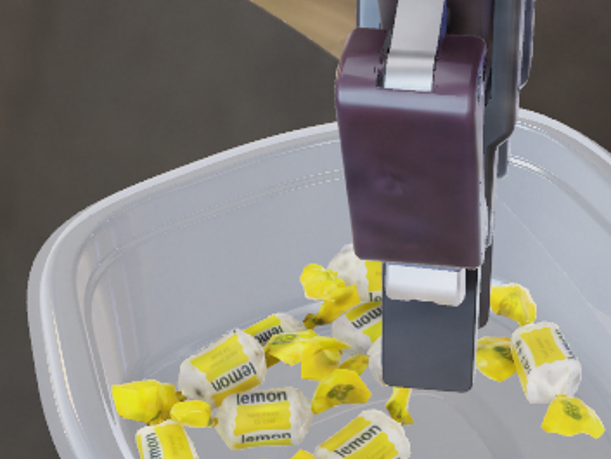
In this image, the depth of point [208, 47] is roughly 72 cm.
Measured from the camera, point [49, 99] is 70 cm away.
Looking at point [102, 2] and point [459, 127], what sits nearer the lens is point [459, 127].
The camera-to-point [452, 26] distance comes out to 43 cm.
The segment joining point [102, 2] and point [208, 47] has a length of 5 cm.
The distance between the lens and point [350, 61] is 41 cm.
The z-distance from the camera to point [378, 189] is 43 cm.
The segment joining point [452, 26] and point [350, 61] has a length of 3 cm.
